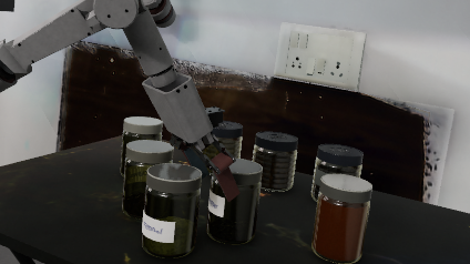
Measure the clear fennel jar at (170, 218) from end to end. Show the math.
True size ≈ 9.1 cm
Edges: (167, 258), (172, 194)
Size in pixels = √((172 - 167)² + (258 - 194)²) = 64 px
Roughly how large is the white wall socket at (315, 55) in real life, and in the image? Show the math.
True size ≈ 22.5 cm
Edges: (277, 50), (362, 62)
Size in pixels = √((362 - 277)² + (62 - 50)²) = 86 px
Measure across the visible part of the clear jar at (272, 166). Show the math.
True size ≈ 8.2 cm
Edges: (270, 190), (275, 150)
Size in pixels = √((275 - 270)² + (190 - 150)²) = 40 px
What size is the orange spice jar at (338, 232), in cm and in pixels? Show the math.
True size ≈ 9.2 cm
Edges: (334, 262), (343, 202)
Size in pixels = √((343 - 334)² + (262 - 202)²) = 61 px
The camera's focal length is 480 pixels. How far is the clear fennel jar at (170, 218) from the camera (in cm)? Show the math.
Depth = focal length × true size / size in pixels = 480 × 9.1 / 64 = 68.2 cm
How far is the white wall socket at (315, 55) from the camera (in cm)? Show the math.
Depth = focal length × true size / size in pixels = 480 × 22.5 / 86 = 125.6 cm
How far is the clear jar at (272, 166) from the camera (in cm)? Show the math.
Depth = focal length × true size / size in pixels = 480 × 8.2 / 40 = 98.4 cm
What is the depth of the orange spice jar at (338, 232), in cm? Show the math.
Depth = focal length × true size / size in pixels = 480 × 9.2 / 61 = 72.4 cm
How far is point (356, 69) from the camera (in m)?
1.189
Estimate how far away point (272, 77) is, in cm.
129.7
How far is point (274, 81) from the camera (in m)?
1.295
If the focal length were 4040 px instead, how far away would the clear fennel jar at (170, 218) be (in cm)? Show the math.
Depth = focal length × true size / size in pixels = 4040 × 9.1 / 64 = 574.4 cm
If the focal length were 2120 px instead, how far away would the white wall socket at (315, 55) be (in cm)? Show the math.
Depth = focal length × true size / size in pixels = 2120 × 22.5 / 86 = 554.7 cm
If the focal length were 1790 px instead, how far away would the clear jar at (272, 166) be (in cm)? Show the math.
Depth = focal length × true size / size in pixels = 1790 × 8.2 / 40 = 366.9 cm
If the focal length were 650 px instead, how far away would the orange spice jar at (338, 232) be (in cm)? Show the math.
Depth = focal length × true size / size in pixels = 650 × 9.2 / 61 = 98.0 cm
